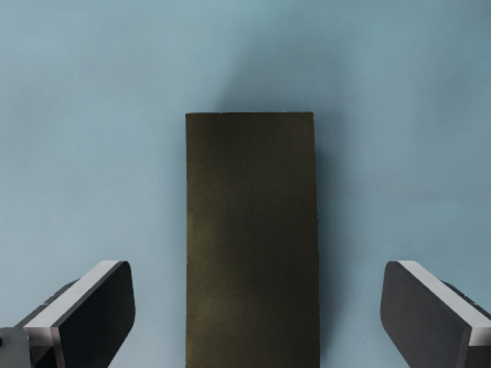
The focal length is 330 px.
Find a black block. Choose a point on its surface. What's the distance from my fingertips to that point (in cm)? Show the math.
Where the fingertips would meet: at (257, 286), depth ~ 10.4 cm
Black block: at (269, 349), depth ~ 11.6 cm
Forward = object depth - fingertip depth = 11.6 - 10.4 = 1.2 cm
Right of the fingertips ~ 0.4 cm
Down from the fingertips ~ 2.5 cm
Total distance = sqrt(forward**2 + right**2 + down**2) = sqrt(1.2**2 + 0.4**2 + 2.5**2) = 2.8 cm
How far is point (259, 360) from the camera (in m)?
0.116
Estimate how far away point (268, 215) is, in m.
0.120
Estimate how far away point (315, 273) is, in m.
0.118
